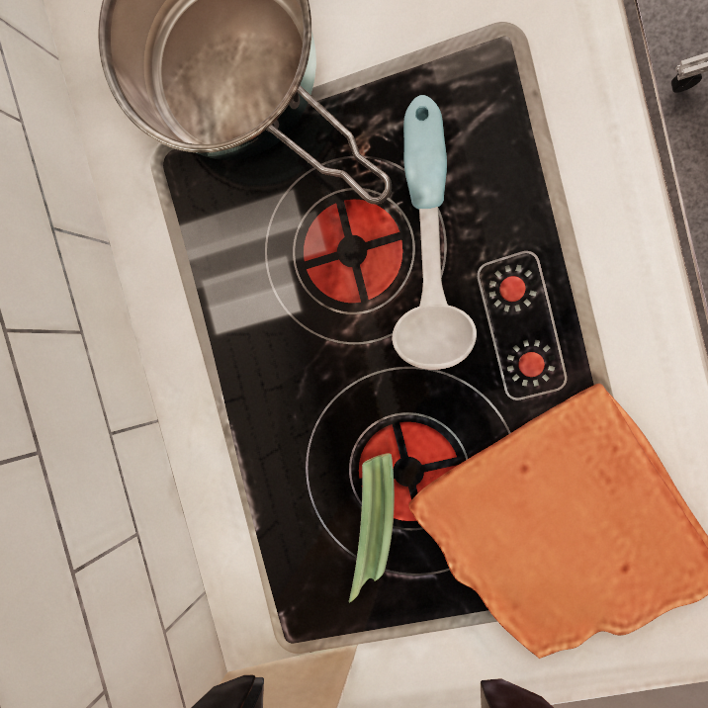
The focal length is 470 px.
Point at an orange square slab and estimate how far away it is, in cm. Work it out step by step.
Position in the image: (576, 516)
Edges: (505, 437), (629, 633)
Size in pixels = √((629 - 505)² + (633 - 437)²) = 232 px
Physical size ≈ 10.9 cm
Distance from the camera = focal length · physical size / size in pixels = 470 · 10.9 / 232 = 22.1 cm
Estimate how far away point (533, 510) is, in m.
0.222
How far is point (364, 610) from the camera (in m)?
0.244
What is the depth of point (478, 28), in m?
0.221
